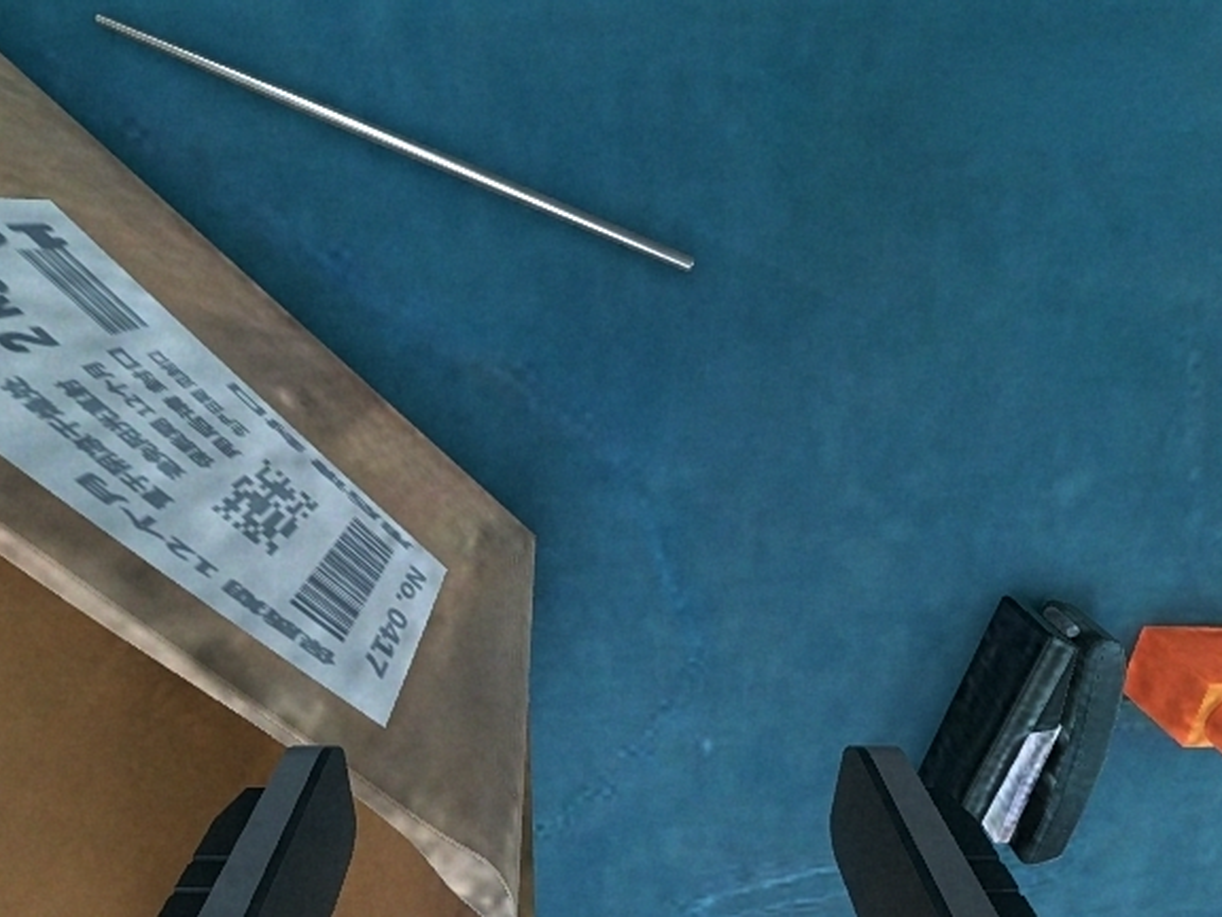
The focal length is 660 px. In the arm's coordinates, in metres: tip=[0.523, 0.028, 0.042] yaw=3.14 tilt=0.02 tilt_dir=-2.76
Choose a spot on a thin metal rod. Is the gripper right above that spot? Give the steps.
Thin metal rod: at (295, 98)
Where the gripper would land: (577, 448)
Error right in the picture: about -0.079 m
Error up in the picture: about 0.109 m
Picture right, in the arm's axes = (cos(yaw), sin(yaw)) = (cos(3.14), sin(3.14)) = (-1.000, 0.002)
Picture up, in the arm's axes = (-sin(yaw), cos(yaw)) = (-0.002, -1.000)
Move = error right * picture right + error up * picture up = -0.079 * (-1.000, 0.002) + 0.109 * (-0.002, -1.000) = (0.079, -0.109) m
Goal = tip + move = (0.523, 0.028) + (0.079, -0.109) = (0.602, -0.081) m
Length of the move = sqrt(0.079^2 + (-0.109)^2) = 0.135 m
Lined up (within 0.02 m)? 0.135 >= 0.02, so no
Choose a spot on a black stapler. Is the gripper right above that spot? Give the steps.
Black stapler: at (1055, 722)
Where the gripper would land: (577, 448)
Error right in the picture: about 0.182 m
Error up in the picture: about -0.105 m
Picture right, in the arm's axes = (cos(yaw), sin(yaw)) = (cos(3.14), sin(3.14)) = (-1.000, 0.002)
Picture up, in the arm's axes = (-sin(yaw), cos(yaw)) = (-0.002, -1.000)
Move = error right * picture right + error up * picture up = 0.182 * (-1.000, 0.002) + (-0.105) * (-0.002, -1.000) = (-0.182, 0.105) m
Goal = tip + move = (0.523, 0.028) + (-0.182, 0.105) = (0.341, 0.133) m
Length of the move = sqrt((-0.182)^2 + 0.105^2) = 0.210 m
Lined up (within 0.02 m)? 0.210 >= 0.02, so no
